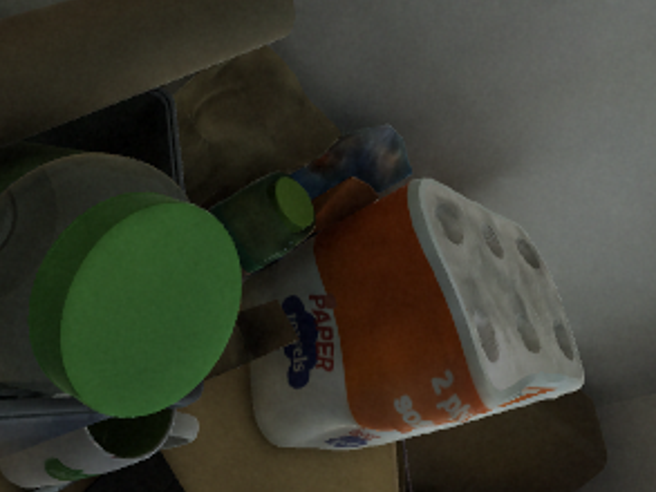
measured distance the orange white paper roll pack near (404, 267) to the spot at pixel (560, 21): 334 millimeters
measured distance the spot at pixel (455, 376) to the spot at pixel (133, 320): 448 millimeters
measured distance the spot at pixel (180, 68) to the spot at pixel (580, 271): 965 millimeters
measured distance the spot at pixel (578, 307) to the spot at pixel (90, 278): 1130 millimeters
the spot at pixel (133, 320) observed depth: 161 millimeters
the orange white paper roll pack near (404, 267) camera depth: 615 millimeters
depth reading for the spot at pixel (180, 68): 227 millimeters
